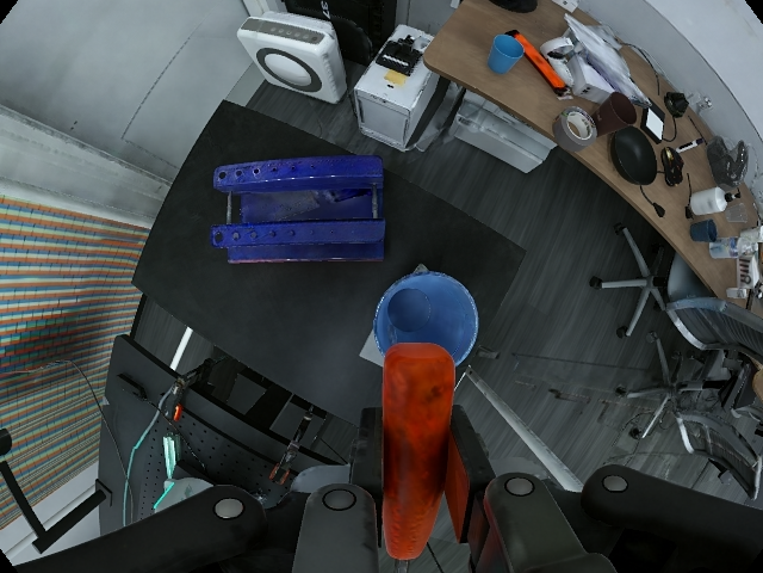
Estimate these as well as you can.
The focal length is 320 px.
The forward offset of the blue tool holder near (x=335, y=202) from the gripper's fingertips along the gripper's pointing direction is 313 millimetres.
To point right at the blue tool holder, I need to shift 67 millimetres left and 125 millimetres up.
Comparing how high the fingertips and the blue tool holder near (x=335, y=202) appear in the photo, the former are lower.
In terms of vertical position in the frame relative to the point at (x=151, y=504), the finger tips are further up.
